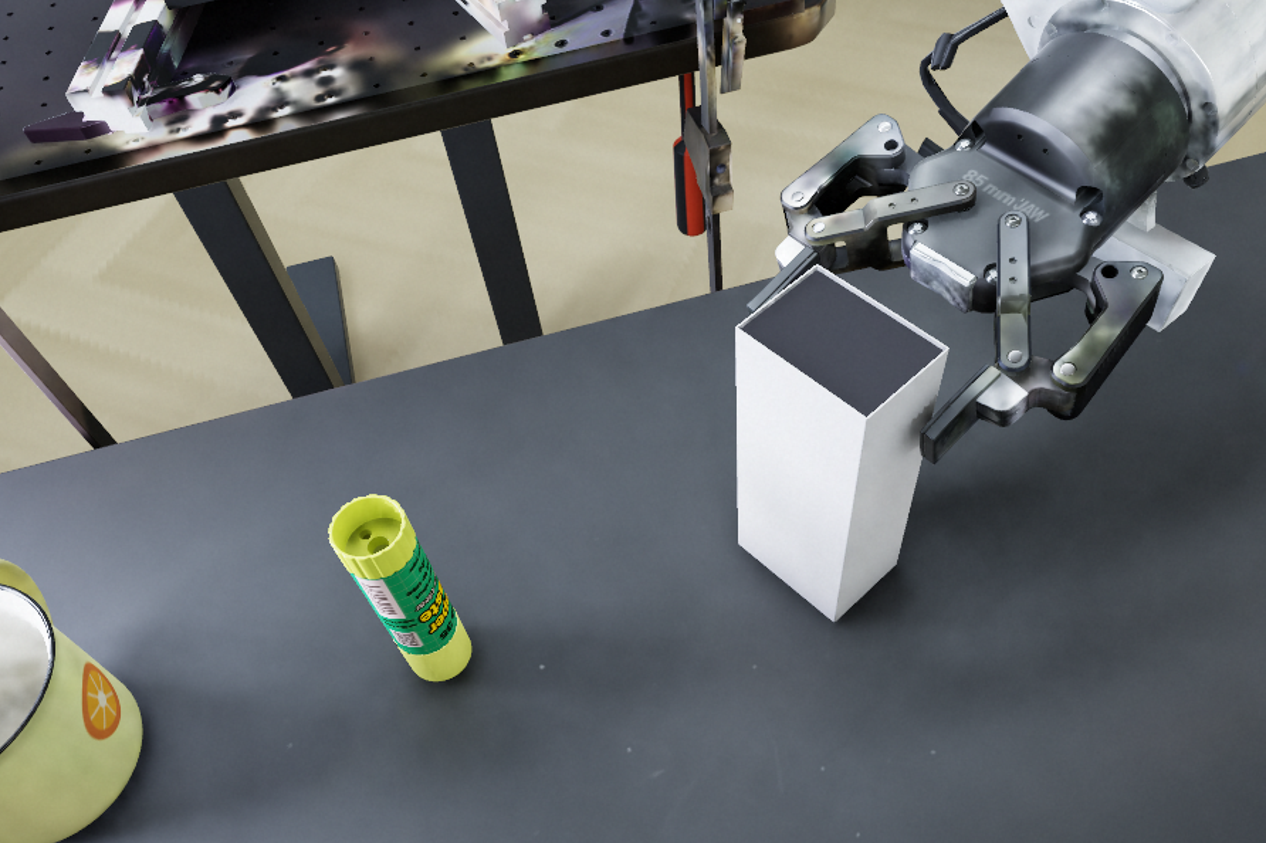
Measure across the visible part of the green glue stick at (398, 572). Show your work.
Physical size ≈ 2.9 cm
Endpoints: (363, 594), (426, 556)
Apparent size = √((426 − 363)² + (594 − 556)²) = 74 px
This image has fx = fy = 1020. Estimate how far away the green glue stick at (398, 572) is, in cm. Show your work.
Distance = focal length × physical size / apparent size = 1020 × 2.9 / 74 = 40.0 cm
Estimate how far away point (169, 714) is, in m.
0.484
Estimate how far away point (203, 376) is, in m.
1.609
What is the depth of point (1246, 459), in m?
0.515
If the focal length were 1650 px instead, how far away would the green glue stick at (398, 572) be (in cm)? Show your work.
Distance = focal length × physical size / apparent size = 1650 × 2.9 / 74 = 64.7 cm
